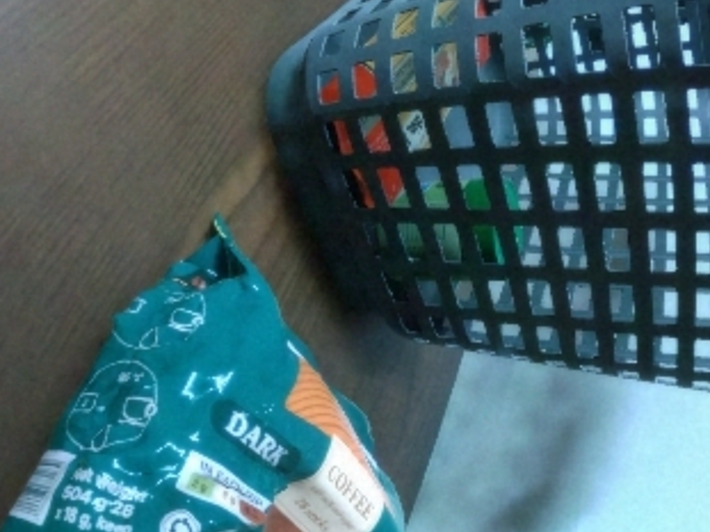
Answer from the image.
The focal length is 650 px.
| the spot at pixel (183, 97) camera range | 30.8 cm |
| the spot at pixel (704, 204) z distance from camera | 49.4 cm |
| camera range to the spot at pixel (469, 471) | 54.9 cm |
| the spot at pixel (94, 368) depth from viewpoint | 23.8 cm |
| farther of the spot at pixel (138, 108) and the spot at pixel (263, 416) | The spot at pixel (138, 108) |
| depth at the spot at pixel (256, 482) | 23.3 cm |
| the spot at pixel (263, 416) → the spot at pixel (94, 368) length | 6.9 cm |
